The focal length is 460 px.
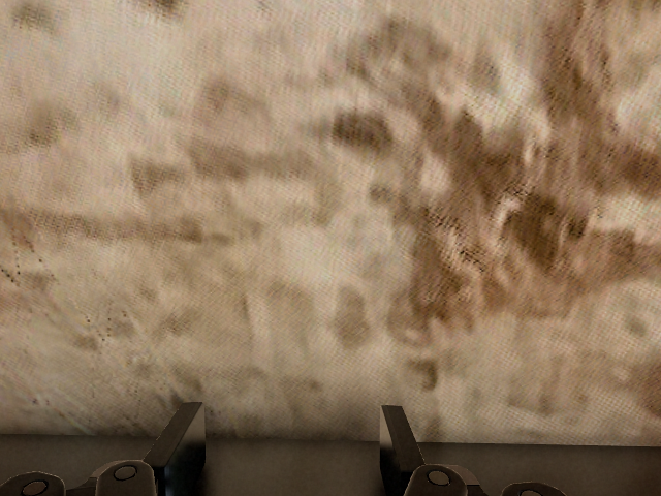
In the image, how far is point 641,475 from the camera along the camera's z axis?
15.2 cm

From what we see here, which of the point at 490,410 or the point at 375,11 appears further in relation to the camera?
the point at 490,410

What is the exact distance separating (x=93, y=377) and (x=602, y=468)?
0.574ft

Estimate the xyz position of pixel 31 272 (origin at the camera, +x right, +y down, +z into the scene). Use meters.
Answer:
(-0.100, 0.008, 0.147)

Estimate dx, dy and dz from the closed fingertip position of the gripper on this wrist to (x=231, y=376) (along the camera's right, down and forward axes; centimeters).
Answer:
(-2.2, -1.5, 0.5)

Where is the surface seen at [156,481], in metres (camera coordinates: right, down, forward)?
(-0.043, 0.057, 0.110)

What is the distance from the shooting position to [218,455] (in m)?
0.15

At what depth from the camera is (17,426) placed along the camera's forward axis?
161 millimetres

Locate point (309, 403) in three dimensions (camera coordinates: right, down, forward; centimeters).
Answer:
(-0.8, 5.5, 16.1)

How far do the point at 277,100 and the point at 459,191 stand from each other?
0.06 meters

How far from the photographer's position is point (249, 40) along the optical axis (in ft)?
0.43

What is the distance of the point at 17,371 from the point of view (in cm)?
15.6

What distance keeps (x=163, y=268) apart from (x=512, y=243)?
0.11m

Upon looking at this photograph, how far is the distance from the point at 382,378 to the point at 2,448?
13.5 cm

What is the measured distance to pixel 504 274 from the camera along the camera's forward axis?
0.15m

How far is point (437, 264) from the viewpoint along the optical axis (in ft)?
0.49

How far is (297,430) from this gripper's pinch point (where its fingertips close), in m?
0.01

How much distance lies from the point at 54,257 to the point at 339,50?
0.370 ft

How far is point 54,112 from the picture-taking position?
0.443 feet

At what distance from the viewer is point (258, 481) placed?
0.14m

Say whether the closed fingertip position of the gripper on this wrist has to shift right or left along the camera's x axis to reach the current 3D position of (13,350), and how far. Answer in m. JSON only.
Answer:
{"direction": "left", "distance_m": 0.098}

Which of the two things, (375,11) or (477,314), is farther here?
(477,314)

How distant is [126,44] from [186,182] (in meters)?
0.04

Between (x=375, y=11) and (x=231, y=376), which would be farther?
(x=231, y=376)
